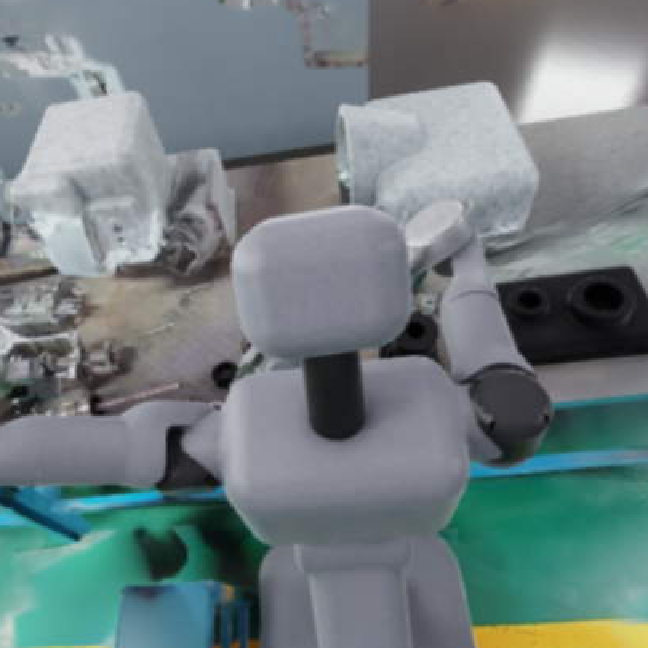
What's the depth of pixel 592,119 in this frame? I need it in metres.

About 1.74 meters

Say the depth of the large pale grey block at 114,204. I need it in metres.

About 1.18 meters

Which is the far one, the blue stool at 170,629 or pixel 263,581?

Pixel 263,581

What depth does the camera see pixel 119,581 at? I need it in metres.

About 1.64 meters

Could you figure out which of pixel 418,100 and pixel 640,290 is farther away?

Pixel 418,100

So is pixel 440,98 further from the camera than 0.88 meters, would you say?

Yes

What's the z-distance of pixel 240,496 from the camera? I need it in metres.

About 0.59 meters

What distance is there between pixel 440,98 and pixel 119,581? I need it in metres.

About 1.81 meters

